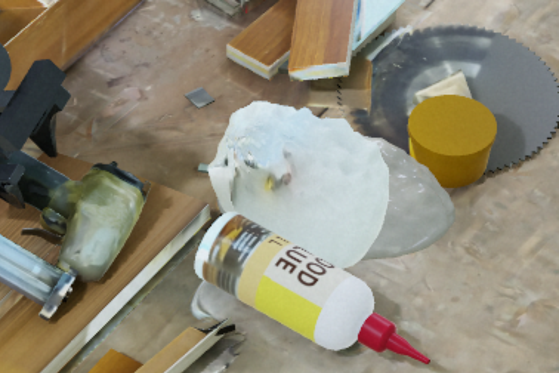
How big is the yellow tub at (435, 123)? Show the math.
Physical size ~ 10.1 cm
Edges: (452, 94), (452, 187)
Apparent size = 187 - 94 = 93 px
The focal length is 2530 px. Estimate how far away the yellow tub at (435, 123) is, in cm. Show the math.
Distance = focal length * physical size / apparent size = 2530 * 10.1 / 93 = 274.8 cm
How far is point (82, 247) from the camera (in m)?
2.540
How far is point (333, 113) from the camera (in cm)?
275.3
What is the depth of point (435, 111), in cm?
266.4
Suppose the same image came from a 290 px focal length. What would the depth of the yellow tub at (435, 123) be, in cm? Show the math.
Distance = focal length * physical size / apparent size = 290 * 10.1 / 93 = 31.5 cm
